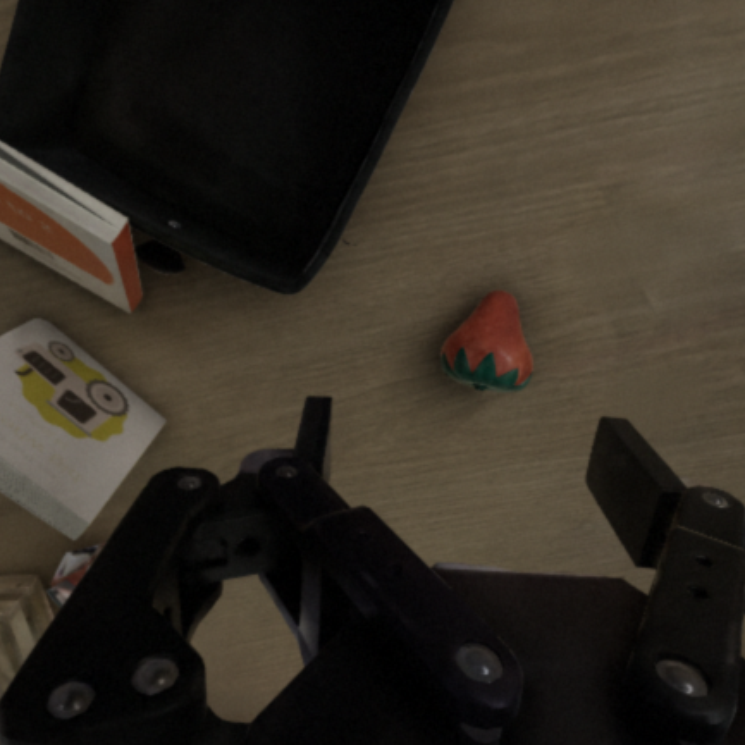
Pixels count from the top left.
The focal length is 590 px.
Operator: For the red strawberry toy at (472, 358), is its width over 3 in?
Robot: nope
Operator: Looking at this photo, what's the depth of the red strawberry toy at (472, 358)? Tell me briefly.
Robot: The depth is 11.0 in.
